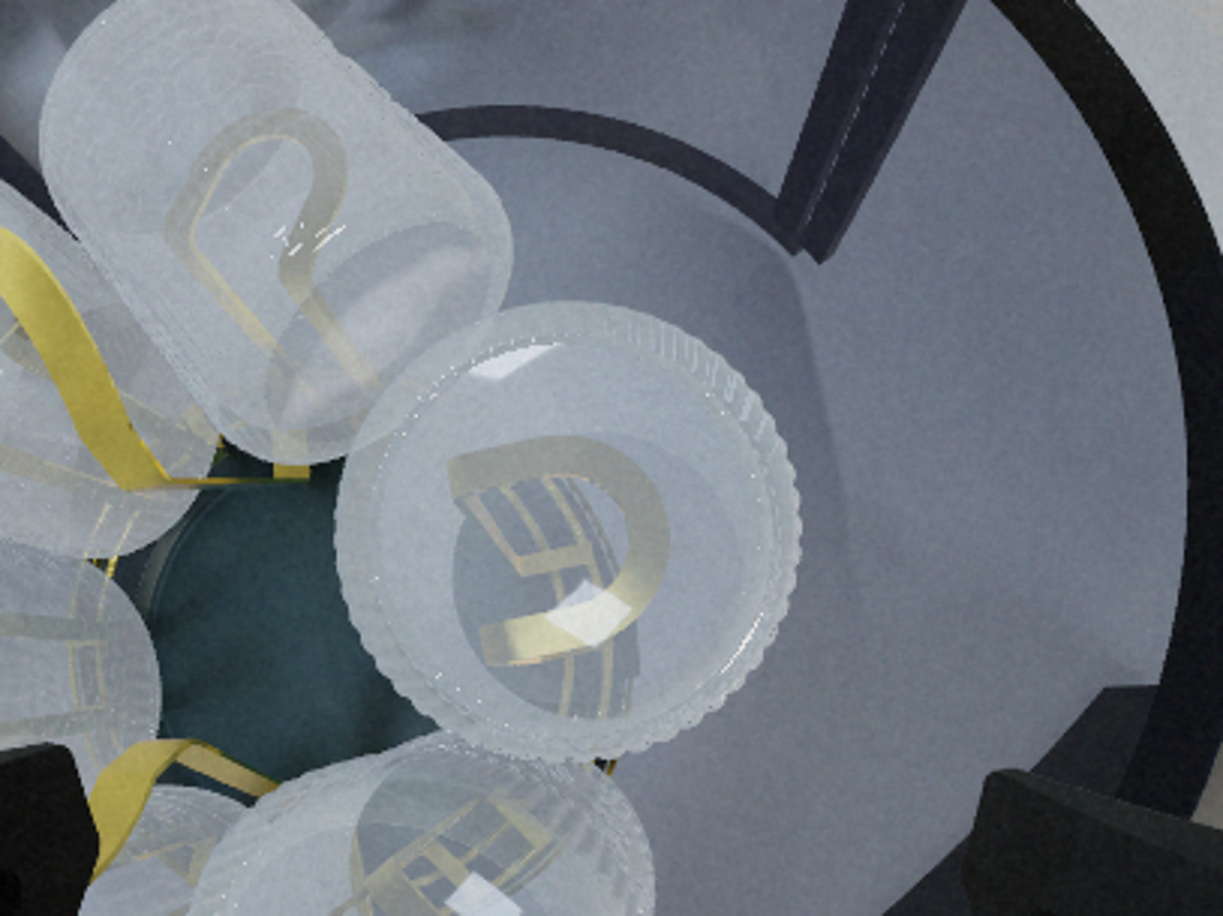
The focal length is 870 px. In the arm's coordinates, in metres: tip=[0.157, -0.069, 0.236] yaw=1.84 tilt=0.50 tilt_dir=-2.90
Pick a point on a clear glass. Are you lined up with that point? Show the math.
Clear glass: pixel (527, 515)
Going straight down, the gripper lands at: (562, 721)
Gap right in the image ≈ -0.001 m
Gap up in the image ≈ 0.040 m
Image right, in the arm's axes = (cos(yaw), sin(yaw)) = (cos(1.84), sin(1.84)) = (-0.266, 0.964)
Image up, in the arm's axes = (-sin(yaw), cos(yaw)) = (-0.964, -0.266)
Move = gap right × image right + gap up × image up = -0.001 × (-0.266, 0.964) + 0.040 × (-0.964, -0.266) = (-0.038, -0.012) m
Target = tip + move = (0.157, -0.069) + (-0.038, -0.012) = (0.119, -0.081) m
Length of the move = √((-0.038)² + (-0.012)²) = 0.040 m
Lined up (within 0.02 m)? 0.040 ≥ 0.02, so no
